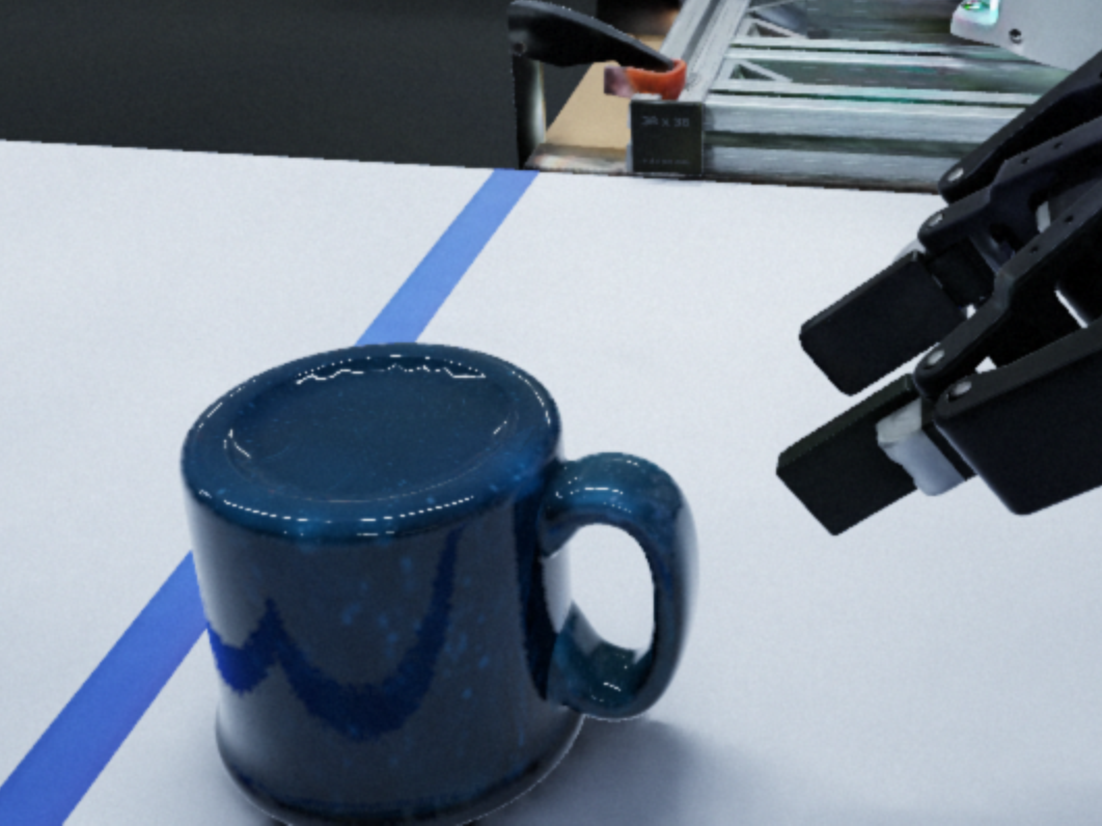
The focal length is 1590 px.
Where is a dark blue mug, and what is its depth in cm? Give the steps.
Position in the image: (430, 580)
Endpoints: (203, 613), (698, 545)
Apparent span = √((698 − 203)² + (613 − 545)²) = 500 px
Actual span ≈ 12.3 cm
Depth = focal length × actual span / apparent span = 1590 × 12.3 / 500 = 39.1 cm
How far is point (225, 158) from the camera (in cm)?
82.7
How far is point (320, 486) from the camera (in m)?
0.384
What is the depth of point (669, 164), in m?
0.796
